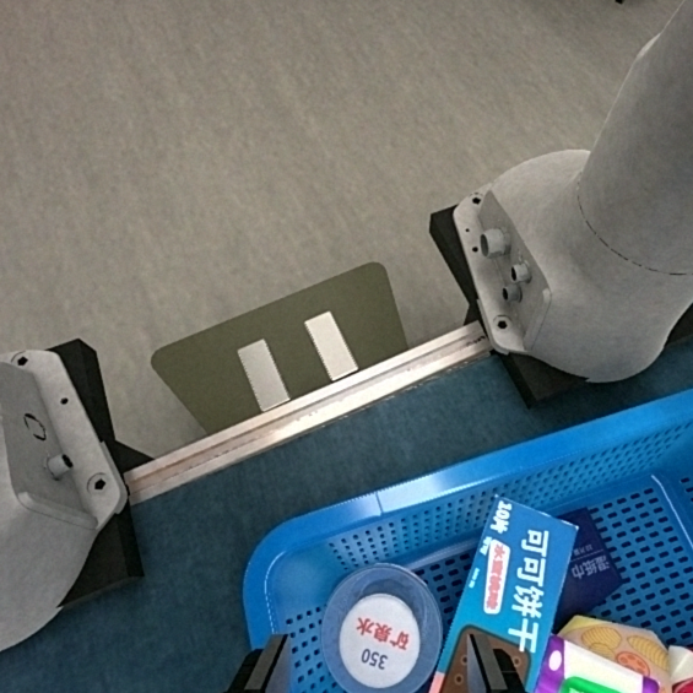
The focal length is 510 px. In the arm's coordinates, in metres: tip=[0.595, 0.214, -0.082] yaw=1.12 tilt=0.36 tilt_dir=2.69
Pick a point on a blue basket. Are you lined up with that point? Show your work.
Blue basket: at (687, 431)
Where the gripper would land: (379, 655)
Offset right in the image ≈ 0.207 m
Offset up in the image ≈ 0.118 m
Image right, in the arm's axes = (cos(yaw), sin(yaw)) = (cos(1.12), sin(1.12)) = (0.436, 0.900)
Image up, in the arm's axes = (-sin(yaw), cos(yaw)) = (-0.900, 0.436)
Move = offset right * image right + offset up * image up = 0.207 * (0.436, 0.900) + 0.118 * (-0.900, 0.436) = (-0.016, 0.238) m
Target = tip + move = (0.595, 0.214) + (-0.016, 0.238) = (0.579, 0.452) m
Distance to move = sqrt((-0.016)^2 + 0.238^2) = 0.239 m
Lined up (within 0.02 m)? 0.239 >= 0.02, so no
